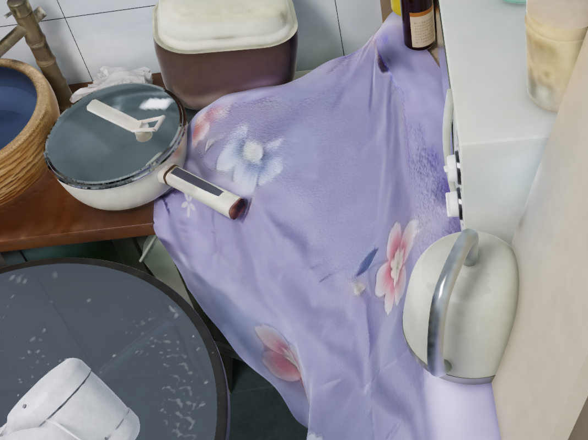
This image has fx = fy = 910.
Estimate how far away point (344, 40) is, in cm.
210.9
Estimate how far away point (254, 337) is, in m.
1.809
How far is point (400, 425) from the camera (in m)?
1.326
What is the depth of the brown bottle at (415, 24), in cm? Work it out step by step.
Real span ≈ 6.1 cm
Edges: (402, 25), (434, 23)
Span in pixels = √((434 − 402)² + (25 − 23)²) = 32 px
Depth = focal length × real span / span in pixels = 910 × 6.1 / 32 = 173.5 cm
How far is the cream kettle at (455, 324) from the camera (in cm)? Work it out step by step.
Real span ≈ 20.3 cm
Edges: (442, 378), (479, 231)
Span in pixels = √((479 − 442)² + (378 − 231)²) = 152 px
Depth = focal length × real span / span in pixels = 910 × 20.3 / 152 = 121.5 cm
